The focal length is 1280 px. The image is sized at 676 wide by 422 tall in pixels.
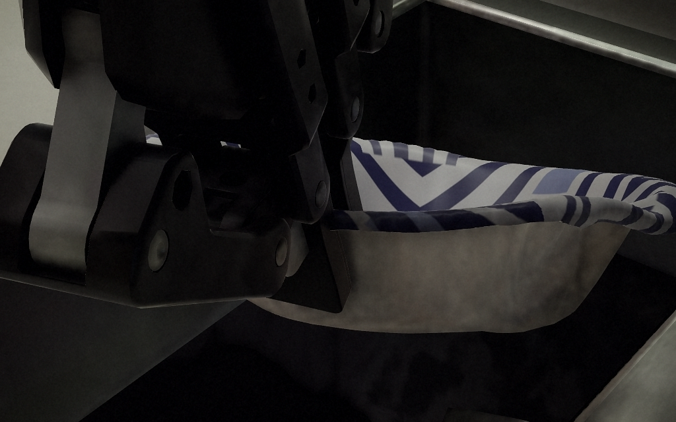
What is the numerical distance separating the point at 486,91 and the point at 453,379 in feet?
0.747

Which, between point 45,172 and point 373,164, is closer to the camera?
point 45,172

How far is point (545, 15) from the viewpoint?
0.440m

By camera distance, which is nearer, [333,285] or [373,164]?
[333,285]

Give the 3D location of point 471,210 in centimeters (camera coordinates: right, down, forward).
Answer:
(2.7, 0.0, 25.7)

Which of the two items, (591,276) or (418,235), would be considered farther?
(591,276)

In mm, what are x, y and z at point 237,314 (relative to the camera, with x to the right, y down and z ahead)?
(-57, 59, 730)

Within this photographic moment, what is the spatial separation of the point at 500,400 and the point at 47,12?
480 millimetres

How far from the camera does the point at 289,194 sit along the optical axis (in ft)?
0.762

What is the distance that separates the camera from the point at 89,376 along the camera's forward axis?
0.382 m

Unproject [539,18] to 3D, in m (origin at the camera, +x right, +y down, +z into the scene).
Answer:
(0.069, -0.066, 0.437)

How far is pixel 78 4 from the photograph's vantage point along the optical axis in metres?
0.177

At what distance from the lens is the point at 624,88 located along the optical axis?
1.387 feet

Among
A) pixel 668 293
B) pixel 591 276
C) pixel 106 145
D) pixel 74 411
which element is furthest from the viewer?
pixel 668 293

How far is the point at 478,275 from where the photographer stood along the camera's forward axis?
0.910 feet

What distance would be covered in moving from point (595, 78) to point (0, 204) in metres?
0.283

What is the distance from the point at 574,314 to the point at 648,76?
18.7 centimetres

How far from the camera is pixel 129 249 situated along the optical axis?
17.5 centimetres

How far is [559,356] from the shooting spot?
0.596 metres

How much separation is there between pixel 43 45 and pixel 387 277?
117 millimetres

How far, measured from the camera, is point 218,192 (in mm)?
232

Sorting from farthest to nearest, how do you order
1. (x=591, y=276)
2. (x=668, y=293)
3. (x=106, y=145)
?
(x=668, y=293) → (x=591, y=276) → (x=106, y=145)

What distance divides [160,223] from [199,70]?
2.5cm
